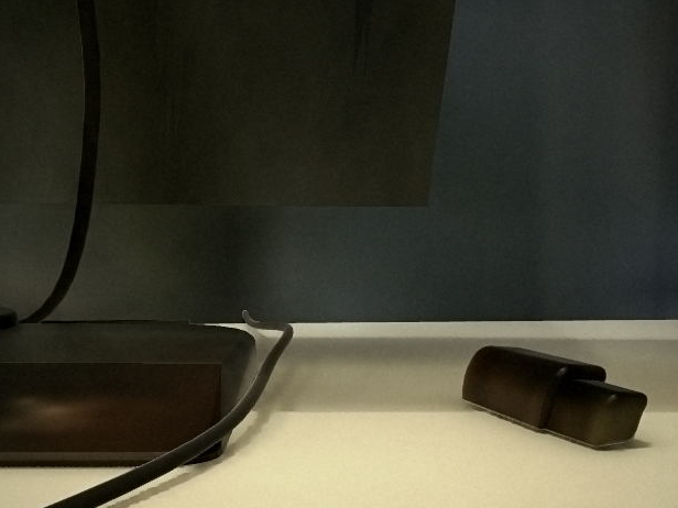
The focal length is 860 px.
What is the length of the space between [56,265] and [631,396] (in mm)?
391

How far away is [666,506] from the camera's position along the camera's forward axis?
6.57 inches

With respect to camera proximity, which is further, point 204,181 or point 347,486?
point 204,181

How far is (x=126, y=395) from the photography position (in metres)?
0.226

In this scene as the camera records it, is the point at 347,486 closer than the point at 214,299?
Yes

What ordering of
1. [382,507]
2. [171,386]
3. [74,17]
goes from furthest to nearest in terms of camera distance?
1. [74,17]
2. [171,386]
3. [382,507]

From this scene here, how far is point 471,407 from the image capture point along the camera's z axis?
0.264 meters

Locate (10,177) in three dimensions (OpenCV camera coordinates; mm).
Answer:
(-184, -43, 485)

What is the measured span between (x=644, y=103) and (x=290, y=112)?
251mm

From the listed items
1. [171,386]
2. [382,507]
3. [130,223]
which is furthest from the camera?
[130,223]

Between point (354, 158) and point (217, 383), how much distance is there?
0.913ft

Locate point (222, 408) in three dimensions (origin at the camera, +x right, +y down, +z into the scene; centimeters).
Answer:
(-3.0, 4.1, 22.4)

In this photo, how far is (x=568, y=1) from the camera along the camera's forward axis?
56.6 centimetres

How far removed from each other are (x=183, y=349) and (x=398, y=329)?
0.222m

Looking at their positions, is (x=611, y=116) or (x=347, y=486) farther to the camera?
(x=611, y=116)

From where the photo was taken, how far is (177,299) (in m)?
0.529

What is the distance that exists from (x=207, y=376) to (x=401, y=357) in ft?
0.481

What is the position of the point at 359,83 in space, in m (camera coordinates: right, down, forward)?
(0.011, -0.095, 0.478)

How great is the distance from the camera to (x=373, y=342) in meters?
0.425

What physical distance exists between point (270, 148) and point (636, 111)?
257 millimetres

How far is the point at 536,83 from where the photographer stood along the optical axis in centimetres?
56.4

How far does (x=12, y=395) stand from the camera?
0.738 ft

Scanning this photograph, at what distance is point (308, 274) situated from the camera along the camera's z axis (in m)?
0.542
